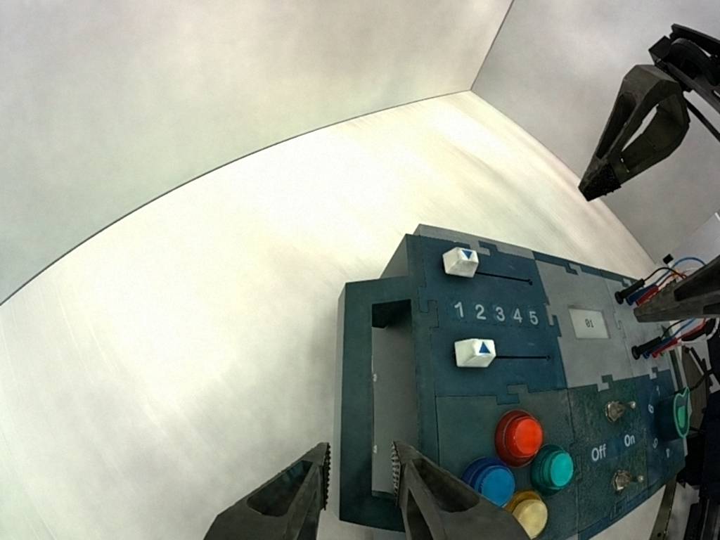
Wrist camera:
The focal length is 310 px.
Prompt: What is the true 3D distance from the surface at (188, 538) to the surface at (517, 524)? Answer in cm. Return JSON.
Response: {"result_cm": 20.8}

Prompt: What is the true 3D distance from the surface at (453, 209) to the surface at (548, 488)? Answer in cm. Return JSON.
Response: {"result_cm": 30.8}

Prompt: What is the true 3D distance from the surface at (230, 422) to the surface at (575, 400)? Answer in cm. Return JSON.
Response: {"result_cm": 23.3}

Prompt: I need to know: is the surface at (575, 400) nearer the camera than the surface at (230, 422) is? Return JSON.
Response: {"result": true}

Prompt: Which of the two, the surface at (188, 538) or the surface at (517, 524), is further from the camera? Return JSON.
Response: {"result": "surface at (188, 538)"}

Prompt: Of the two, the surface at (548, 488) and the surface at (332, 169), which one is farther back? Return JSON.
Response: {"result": "surface at (332, 169)"}

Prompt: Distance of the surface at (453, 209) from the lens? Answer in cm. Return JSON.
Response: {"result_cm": 36.0}

